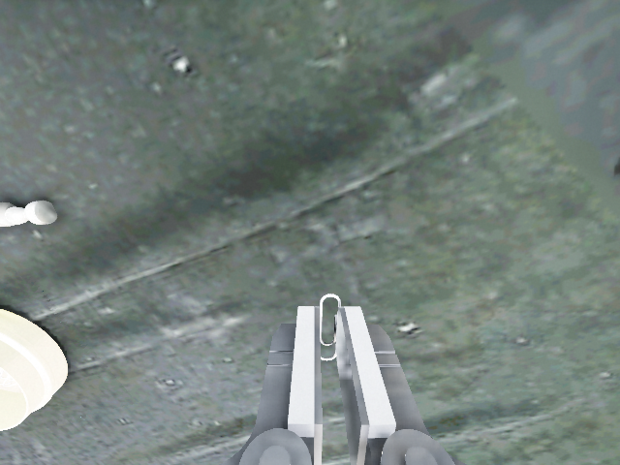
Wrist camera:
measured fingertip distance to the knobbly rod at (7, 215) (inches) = 6.0
